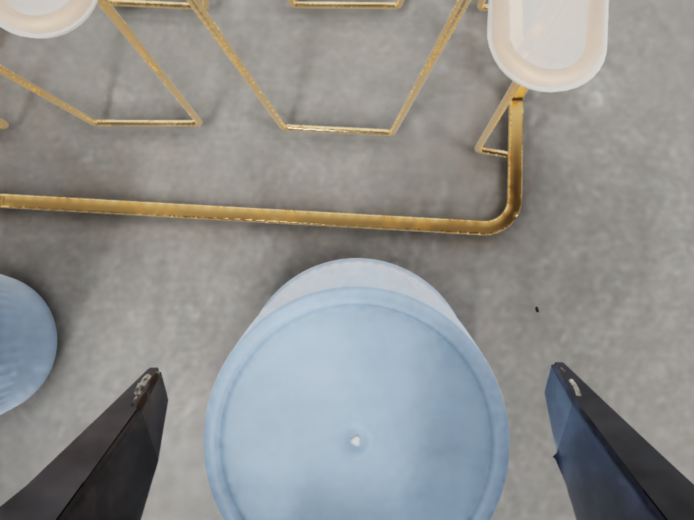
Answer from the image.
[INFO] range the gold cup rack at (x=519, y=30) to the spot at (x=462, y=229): 143 mm.
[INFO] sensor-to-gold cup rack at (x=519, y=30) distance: 90 mm.
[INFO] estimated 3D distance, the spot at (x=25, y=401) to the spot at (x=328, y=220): 145 mm.
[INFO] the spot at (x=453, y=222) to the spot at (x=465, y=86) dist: 60 mm.
